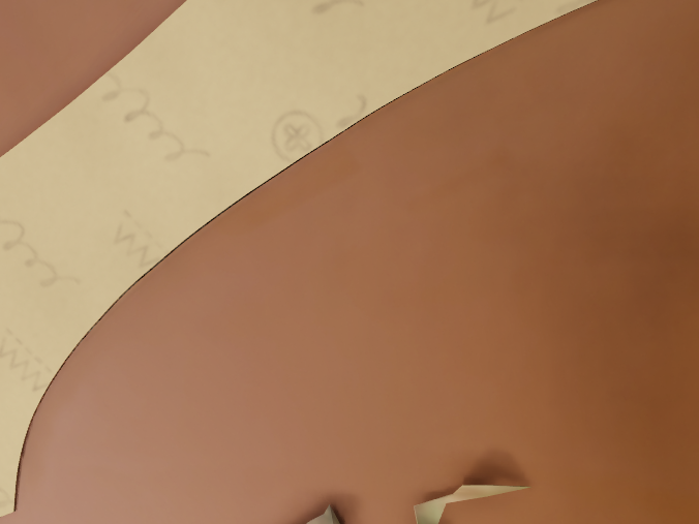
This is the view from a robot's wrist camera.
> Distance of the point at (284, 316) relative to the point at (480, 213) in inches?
Approximately 3 in
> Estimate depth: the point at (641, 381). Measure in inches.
Approximately 9 in
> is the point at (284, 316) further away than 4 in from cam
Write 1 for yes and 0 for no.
1
